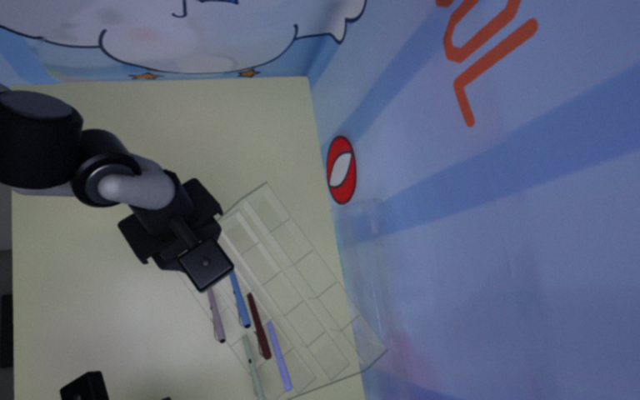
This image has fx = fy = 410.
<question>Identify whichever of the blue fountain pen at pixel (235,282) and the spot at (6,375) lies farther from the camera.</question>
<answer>spot at (6,375)</answer>
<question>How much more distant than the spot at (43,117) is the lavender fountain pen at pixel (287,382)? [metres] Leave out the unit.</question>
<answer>0.357</answer>
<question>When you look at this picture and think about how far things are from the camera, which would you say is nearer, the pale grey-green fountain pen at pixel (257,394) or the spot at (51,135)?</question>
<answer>spot at (51,135)</answer>
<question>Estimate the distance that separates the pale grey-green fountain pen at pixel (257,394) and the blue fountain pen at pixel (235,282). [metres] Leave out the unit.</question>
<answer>0.193</answer>
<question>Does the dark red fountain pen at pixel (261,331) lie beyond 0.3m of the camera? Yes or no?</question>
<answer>Yes.</answer>
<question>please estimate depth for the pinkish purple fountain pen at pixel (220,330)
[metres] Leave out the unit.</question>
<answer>0.712</answer>
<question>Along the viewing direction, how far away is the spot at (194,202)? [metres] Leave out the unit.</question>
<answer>0.470</answer>
